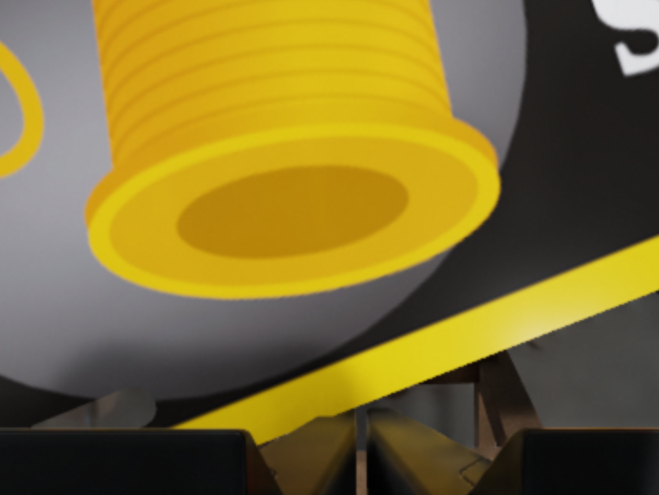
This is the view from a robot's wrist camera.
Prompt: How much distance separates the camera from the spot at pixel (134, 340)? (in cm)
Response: 10.3 centimeters

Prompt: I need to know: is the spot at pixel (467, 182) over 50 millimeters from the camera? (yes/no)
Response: yes

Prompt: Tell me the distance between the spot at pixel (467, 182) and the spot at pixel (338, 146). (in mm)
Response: 19 millimeters

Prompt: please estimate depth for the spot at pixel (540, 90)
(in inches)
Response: 3.8 inches

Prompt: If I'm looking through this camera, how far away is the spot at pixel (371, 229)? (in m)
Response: 0.099 meters

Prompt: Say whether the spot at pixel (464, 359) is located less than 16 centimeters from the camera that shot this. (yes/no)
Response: yes

